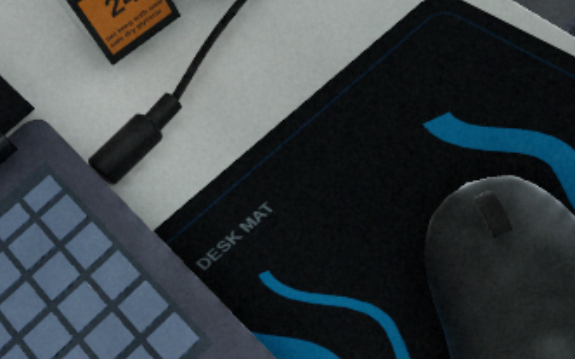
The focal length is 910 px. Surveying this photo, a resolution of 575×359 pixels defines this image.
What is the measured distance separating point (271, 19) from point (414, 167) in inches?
3.83

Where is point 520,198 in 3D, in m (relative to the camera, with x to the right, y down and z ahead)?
(0.069, 0.005, 0.267)

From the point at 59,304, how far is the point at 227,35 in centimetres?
13.0

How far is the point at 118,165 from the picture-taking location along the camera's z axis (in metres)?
0.34

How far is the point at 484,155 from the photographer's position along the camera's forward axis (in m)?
0.31

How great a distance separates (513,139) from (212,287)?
0.11m

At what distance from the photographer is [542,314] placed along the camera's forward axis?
0.769ft

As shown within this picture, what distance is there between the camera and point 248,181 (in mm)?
330

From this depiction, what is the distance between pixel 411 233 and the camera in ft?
0.98

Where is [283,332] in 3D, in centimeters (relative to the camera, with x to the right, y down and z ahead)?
(-0.1, 4.9, 29.3)

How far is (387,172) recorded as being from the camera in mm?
315

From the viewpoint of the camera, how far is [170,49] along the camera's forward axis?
380 millimetres

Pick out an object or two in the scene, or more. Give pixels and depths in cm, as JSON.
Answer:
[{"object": "black carton", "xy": [116, 7], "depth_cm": 36.8}]

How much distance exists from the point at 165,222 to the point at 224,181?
25 mm

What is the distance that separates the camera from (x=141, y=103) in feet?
1.21
